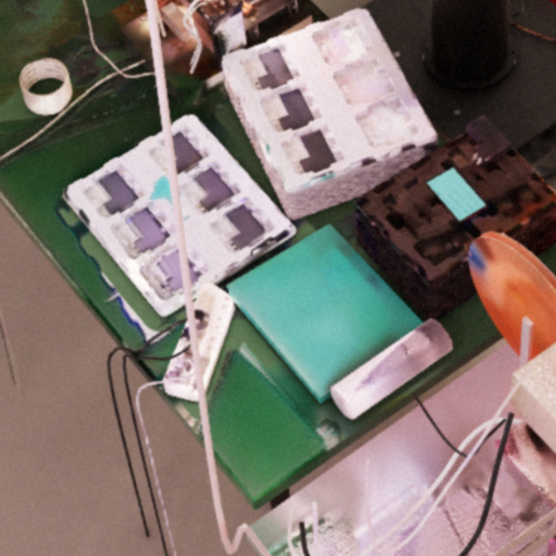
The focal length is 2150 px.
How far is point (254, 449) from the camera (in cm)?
351.7
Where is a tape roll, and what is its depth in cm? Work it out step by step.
Location: (28, 77)
Edge pixels: (39, 59), (53, 114)
Span in the image = √((53 − 39)² + (114 − 59)²) = 57 px
Real span ≈ 10.5 cm
Distance = focal length × real span ÷ span in the image = 2150 × 10.5 ÷ 57 = 396.1 cm
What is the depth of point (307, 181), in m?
3.69
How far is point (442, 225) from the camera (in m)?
3.60
